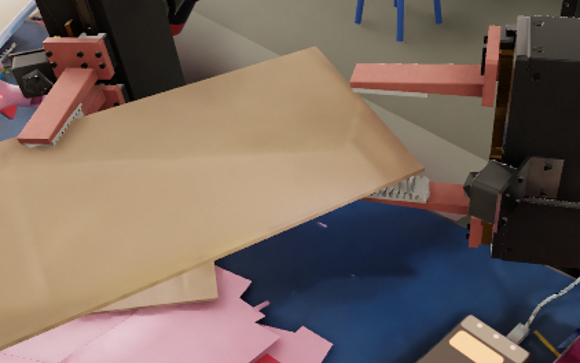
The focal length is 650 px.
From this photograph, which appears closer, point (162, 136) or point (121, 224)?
point (121, 224)

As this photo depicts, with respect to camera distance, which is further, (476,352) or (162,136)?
(476,352)

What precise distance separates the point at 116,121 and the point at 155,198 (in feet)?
0.268

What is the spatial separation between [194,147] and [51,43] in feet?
0.418

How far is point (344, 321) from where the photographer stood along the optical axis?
23.18 inches

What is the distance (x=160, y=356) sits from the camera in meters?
0.539

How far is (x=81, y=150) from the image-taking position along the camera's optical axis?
397 mm

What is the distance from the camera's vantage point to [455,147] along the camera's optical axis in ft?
7.244

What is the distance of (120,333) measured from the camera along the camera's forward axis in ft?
1.828

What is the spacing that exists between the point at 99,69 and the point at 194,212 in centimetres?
15.3

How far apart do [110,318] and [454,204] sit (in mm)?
339

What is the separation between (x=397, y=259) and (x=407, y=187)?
0.267 m

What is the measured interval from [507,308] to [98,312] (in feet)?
1.191

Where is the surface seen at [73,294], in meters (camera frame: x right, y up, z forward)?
(-0.097, -0.052, 0.312)

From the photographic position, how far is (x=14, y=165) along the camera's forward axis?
393 mm

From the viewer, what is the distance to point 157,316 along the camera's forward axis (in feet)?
1.911

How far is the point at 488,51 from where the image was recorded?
310mm

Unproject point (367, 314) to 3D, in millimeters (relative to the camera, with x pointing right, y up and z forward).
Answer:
(71, -122, 592)

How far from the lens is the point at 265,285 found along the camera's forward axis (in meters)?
0.633

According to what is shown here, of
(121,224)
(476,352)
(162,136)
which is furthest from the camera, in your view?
(476,352)

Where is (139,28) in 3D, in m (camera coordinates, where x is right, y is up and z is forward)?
(-0.104, 0.107, 0.481)

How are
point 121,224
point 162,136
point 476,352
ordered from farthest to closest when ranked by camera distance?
point 476,352, point 162,136, point 121,224
